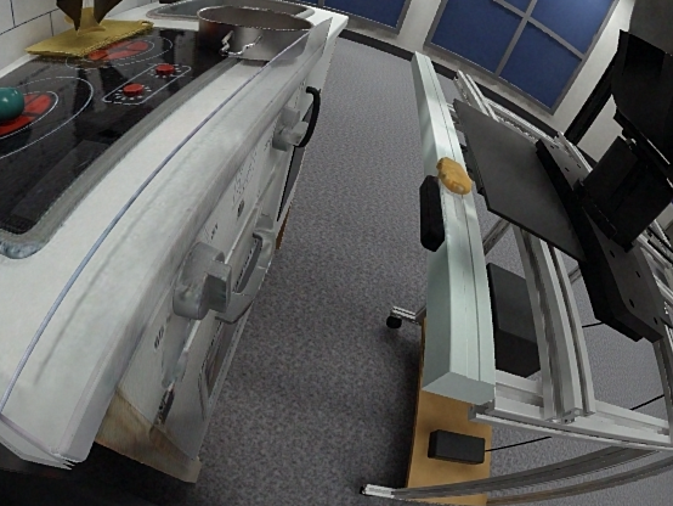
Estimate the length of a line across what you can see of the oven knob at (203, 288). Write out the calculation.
Real size ≈ 3.8 cm
Endpoints: (196, 319), (214, 247)
Size in pixels = sqrt((214 - 196)^2 + (319 - 247)^2) = 74 px
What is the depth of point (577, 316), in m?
0.133
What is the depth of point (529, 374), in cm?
59.2
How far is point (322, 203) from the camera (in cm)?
110.4
